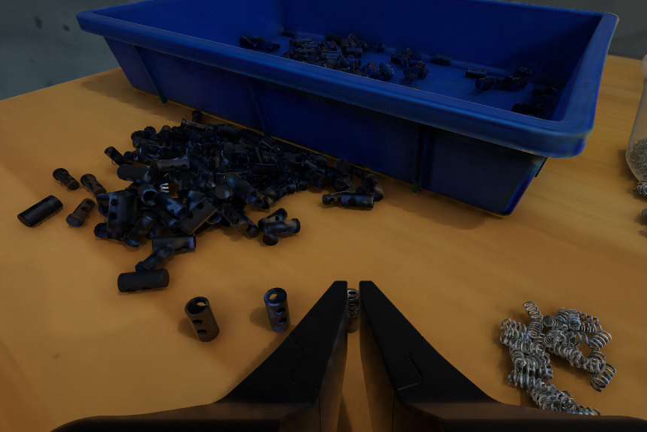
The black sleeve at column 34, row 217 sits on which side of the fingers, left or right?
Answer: left
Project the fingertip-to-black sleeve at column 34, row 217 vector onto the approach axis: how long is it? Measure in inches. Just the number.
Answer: 2.9
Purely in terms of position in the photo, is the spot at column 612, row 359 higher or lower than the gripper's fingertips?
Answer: lower
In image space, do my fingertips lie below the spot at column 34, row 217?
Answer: yes
